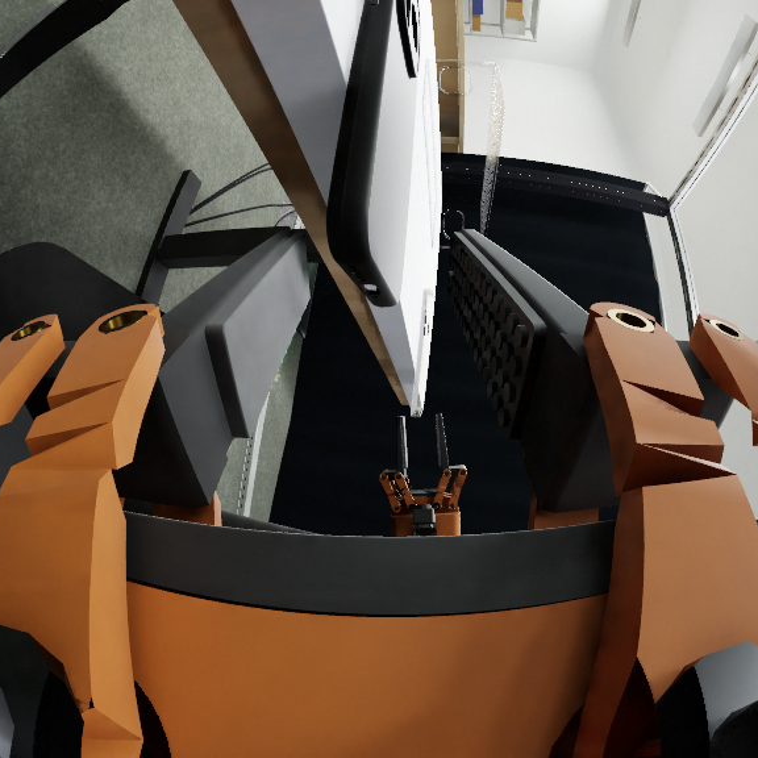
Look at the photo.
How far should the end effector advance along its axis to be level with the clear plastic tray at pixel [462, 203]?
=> 348 millimeters.
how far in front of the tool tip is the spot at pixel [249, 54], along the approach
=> 11 millimeters.
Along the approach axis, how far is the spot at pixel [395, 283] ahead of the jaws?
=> 31 millimeters.
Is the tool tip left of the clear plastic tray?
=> Yes.
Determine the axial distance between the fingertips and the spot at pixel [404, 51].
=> 58 millimeters.
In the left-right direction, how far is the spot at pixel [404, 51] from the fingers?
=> 10 millimeters to the right.
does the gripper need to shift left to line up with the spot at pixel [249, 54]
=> Yes.
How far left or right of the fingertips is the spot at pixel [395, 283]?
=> 7 millimeters to the right.
